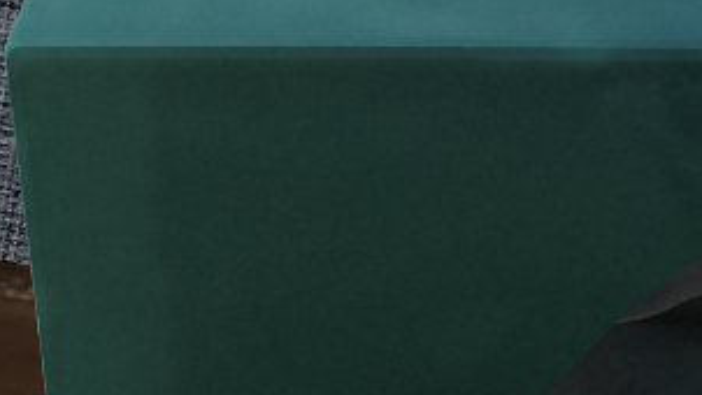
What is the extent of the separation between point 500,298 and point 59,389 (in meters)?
0.029

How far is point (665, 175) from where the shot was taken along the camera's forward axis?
102mm

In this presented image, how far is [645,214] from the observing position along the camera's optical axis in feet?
0.338

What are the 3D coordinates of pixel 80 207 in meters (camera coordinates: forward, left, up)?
(0.104, 0.016, -0.001)

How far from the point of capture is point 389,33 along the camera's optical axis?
3.90 inches

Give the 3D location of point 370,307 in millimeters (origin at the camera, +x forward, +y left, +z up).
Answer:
(107, -1, -7)

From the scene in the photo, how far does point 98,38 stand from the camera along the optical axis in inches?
3.90

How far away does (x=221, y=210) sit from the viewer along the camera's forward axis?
104 millimetres

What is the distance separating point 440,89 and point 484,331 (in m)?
0.017

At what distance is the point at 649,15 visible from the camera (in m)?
0.101

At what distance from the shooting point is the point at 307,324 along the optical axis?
0.354ft

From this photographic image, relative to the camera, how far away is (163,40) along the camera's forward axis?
3.89 inches

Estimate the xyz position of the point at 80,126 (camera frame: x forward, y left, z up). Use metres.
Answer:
(0.101, 0.016, 0.004)

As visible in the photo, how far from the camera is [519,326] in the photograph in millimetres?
107
